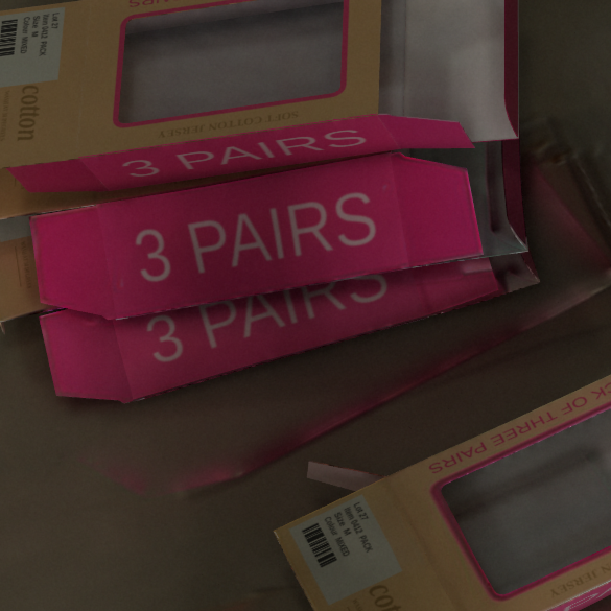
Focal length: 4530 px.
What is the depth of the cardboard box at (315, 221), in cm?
181.4
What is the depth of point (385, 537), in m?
1.677
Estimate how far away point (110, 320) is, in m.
1.816
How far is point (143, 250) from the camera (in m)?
1.803
